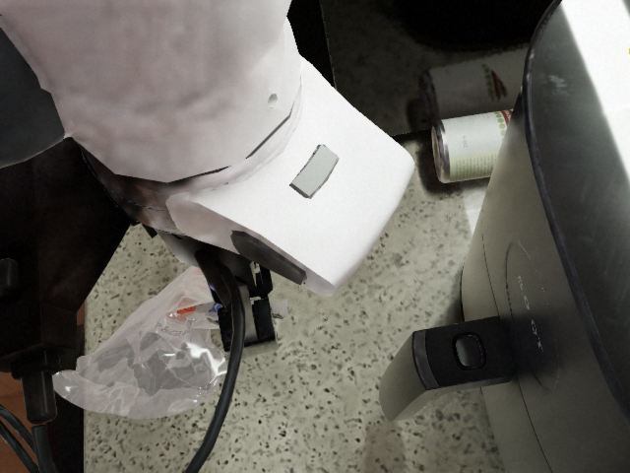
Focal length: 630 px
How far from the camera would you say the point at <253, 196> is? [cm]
21.9cm
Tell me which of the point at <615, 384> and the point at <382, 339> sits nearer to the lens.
The point at <615, 384>
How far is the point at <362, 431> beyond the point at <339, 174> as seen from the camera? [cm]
24.9cm
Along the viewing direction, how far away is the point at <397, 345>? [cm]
49.8cm
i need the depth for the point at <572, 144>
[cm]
22.8cm
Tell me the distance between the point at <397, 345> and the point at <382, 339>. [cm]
1.3cm
